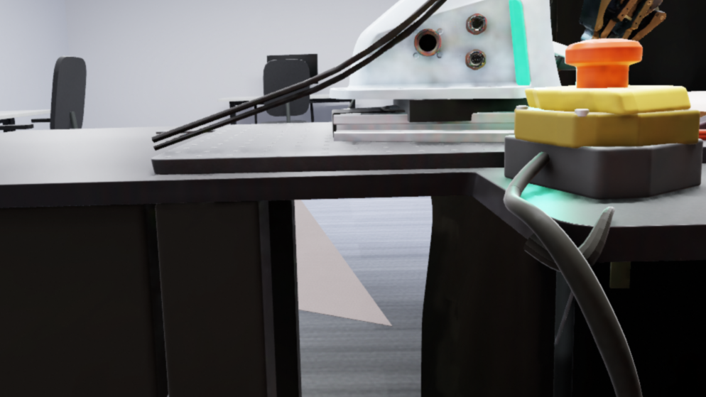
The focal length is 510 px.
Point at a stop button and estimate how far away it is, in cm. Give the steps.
Pixel: (638, 158)
Endpoints: (603, 38), (603, 199)
Span in pixels = 199 - 38 = 161 px
Real span ~ 9.6 cm
Depth = focal length * real span / span in pixels = 510 * 9.6 / 161 = 30.4 cm
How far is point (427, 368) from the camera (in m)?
1.274
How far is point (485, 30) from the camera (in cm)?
44.0
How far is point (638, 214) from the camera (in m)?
0.253
